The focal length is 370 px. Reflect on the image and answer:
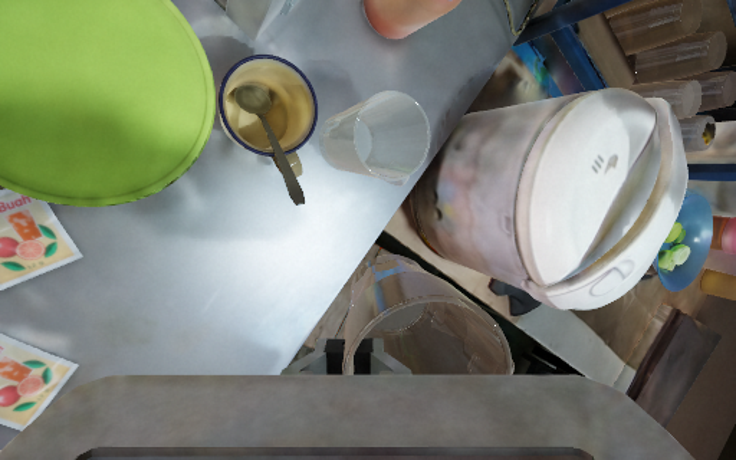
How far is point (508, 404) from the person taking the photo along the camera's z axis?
0.124 m

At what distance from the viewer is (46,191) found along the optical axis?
21.2cm

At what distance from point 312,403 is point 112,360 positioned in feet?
1.126

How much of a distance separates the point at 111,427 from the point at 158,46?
0.209 meters

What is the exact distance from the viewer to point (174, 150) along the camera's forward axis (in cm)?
23.6

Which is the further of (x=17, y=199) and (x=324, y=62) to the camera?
(x=324, y=62)

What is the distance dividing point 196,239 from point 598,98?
1.440 feet

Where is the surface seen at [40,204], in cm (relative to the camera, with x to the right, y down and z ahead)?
(-28.3, -2.2, 32.0)

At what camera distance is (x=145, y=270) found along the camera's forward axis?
36.6 centimetres

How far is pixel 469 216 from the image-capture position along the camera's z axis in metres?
0.456

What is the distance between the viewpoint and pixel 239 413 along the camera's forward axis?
12.0cm

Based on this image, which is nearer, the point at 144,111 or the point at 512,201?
the point at 144,111

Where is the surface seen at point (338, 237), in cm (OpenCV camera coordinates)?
(-3.6, 1.0, 44.9)

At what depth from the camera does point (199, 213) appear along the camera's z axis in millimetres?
378

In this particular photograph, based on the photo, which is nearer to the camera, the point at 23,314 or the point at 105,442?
the point at 105,442

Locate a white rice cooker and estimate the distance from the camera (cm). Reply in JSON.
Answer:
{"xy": [595, 206], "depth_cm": 38.3}

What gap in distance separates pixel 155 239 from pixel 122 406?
277 millimetres

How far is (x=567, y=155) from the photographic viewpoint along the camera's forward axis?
364mm
